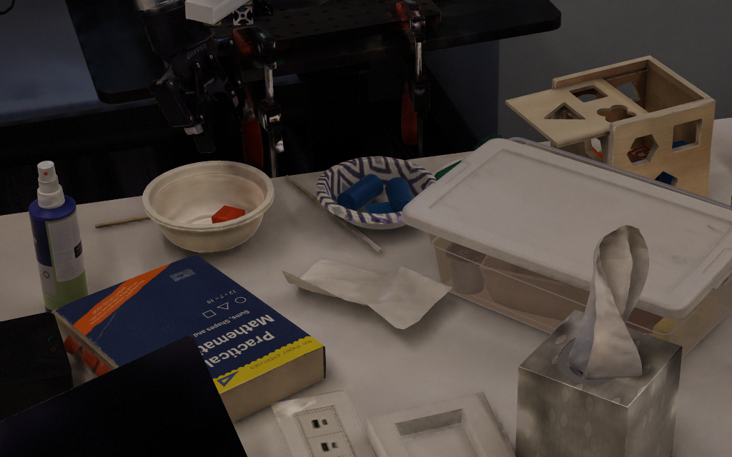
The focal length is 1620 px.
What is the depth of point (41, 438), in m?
1.35
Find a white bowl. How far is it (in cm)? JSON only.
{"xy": [246, 189], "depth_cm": 195.6}
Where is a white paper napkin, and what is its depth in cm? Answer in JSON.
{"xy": [418, 295], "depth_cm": 177.2}
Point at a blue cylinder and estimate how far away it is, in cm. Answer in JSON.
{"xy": [355, 195], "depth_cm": 193.9}
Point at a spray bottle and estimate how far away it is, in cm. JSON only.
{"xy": [58, 240], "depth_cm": 172.8}
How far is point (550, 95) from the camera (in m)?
1.93
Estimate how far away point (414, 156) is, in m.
3.62
